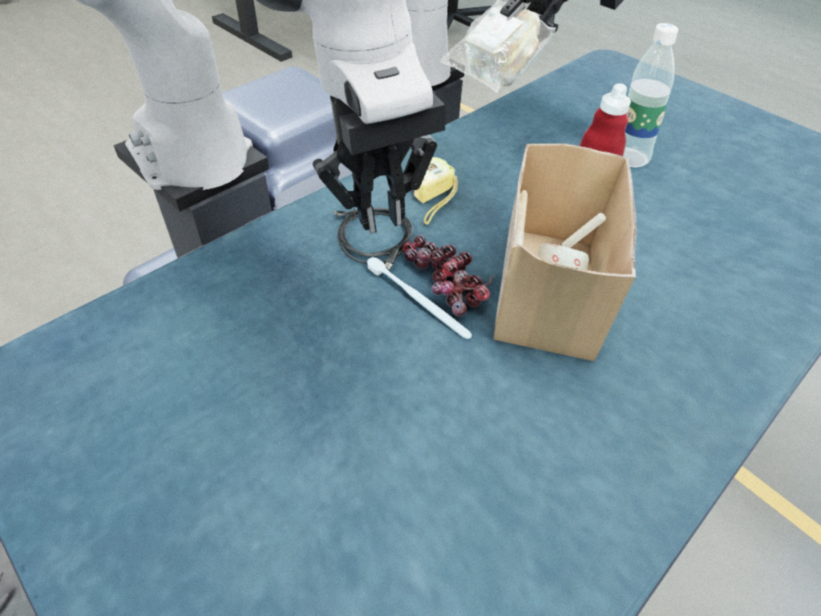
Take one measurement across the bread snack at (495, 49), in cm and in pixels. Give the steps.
Real size ≈ 12.1 cm
Endpoints: (472, 77), (529, 10)
Apparent size = sqrt((529 - 472)^2 + (77 - 10)^2) = 88 px
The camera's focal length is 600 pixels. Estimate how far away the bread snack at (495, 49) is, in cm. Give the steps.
Distance from the camera = focal length * real size / apparent size = 600 * 12.1 / 88 = 82.5 cm
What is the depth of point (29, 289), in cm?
183.5
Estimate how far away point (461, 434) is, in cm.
67.9
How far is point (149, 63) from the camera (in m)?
0.808
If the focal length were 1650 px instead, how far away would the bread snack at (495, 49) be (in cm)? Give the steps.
Distance from the camera = focal length * real size / apparent size = 1650 * 12.1 / 88 = 226.9 cm
